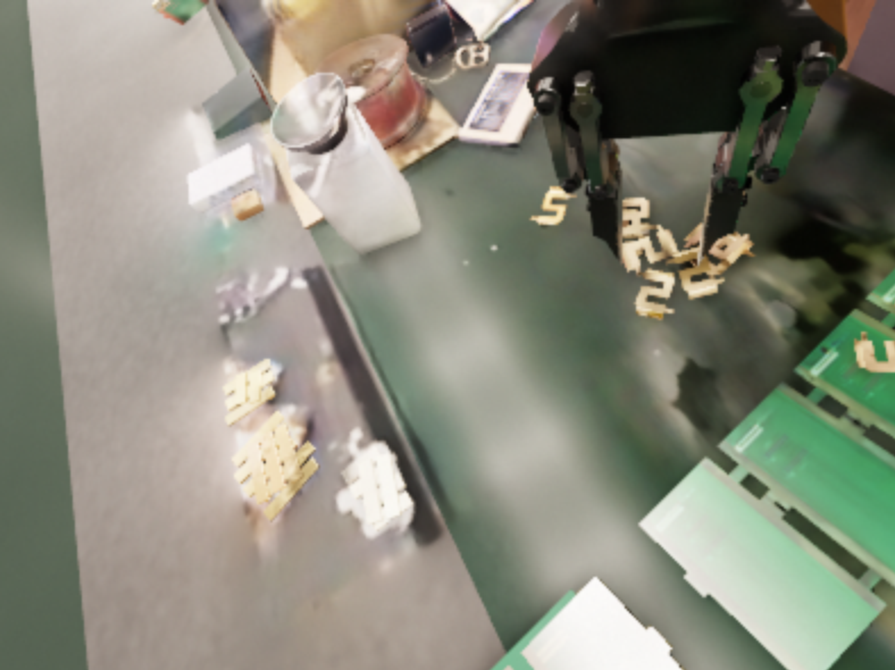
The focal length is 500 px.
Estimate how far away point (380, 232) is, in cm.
32.9
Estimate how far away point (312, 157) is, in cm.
28.2
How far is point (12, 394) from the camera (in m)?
0.394
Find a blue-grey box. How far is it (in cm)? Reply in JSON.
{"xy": [235, 110], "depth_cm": 44.6}
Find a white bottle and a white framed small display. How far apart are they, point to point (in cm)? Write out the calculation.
White bottle: pixel (362, 201), depth ≈ 30.5 cm
White framed small display: pixel (491, 114), depth ≈ 35.9 cm
Gap in the image plane ≈ 11.5 cm
Depth gap = 35.9 - 30.5 = 5.4 cm
Distance = √(gap in the image plane² + depth gap²) = √(11.5² + 5.4²) = 12.7 cm
